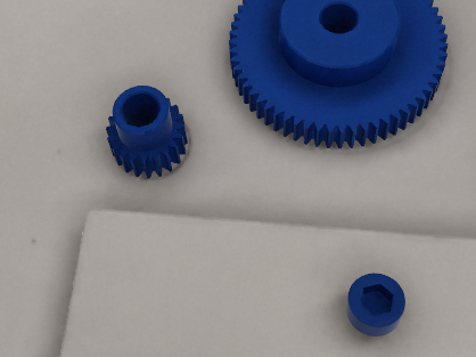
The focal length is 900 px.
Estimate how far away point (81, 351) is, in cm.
22.4
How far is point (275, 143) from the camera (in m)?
0.26
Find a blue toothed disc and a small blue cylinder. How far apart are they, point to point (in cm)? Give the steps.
Blue toothed disc: pixel (357, 49), depth ≈ 24.8 cm
Small blue cylinder: pixel (369, 316), depth ≈ 20.4 cm
Offset across the image ≈ 6.5 cm
Depth offset = 24.8 - 20.4 = 4.4 cm
Total distance = √(offset across the image² + depth offset²) = √(6.5² + 4.4²) = 7.8 cm
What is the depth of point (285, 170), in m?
0.26
